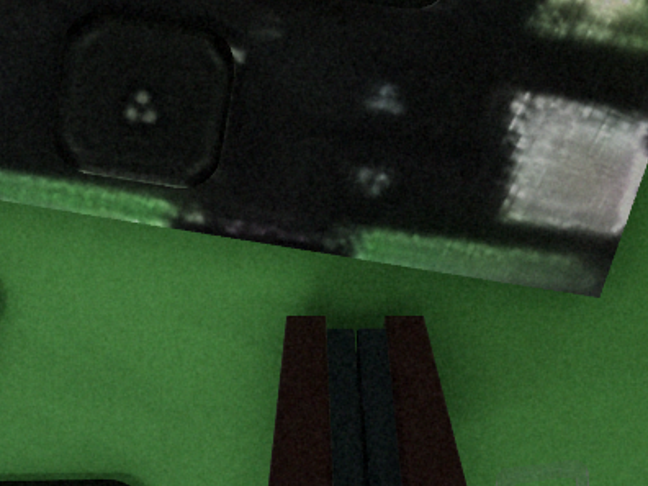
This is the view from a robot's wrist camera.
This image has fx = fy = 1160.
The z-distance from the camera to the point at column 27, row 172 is 0.119 m.
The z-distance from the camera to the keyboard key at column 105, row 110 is 0.114 m.
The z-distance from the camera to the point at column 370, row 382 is 0.120 m.
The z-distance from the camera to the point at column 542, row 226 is 0.124 m.
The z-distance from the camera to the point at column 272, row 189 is 0.121 m.
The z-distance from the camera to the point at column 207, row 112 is 0.115 m.
